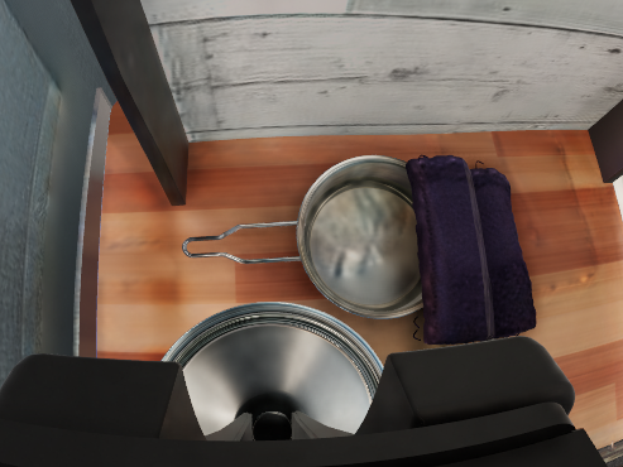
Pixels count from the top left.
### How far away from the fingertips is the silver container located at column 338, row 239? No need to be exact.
About 6 inches.

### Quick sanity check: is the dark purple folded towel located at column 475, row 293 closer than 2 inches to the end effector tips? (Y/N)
N.

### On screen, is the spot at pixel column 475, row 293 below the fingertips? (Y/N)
N.

